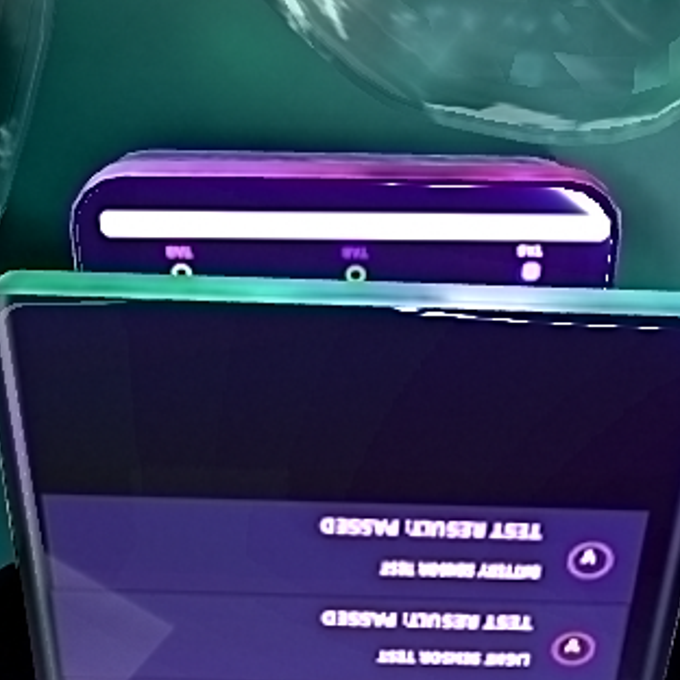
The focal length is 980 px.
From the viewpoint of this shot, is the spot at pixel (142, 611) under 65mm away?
nope

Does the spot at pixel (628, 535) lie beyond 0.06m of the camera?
yep

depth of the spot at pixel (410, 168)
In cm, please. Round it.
about 13cm

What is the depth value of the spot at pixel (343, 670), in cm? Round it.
about 11cm

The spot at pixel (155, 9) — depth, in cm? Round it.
about 15cm

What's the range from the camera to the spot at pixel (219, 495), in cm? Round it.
about 10cm

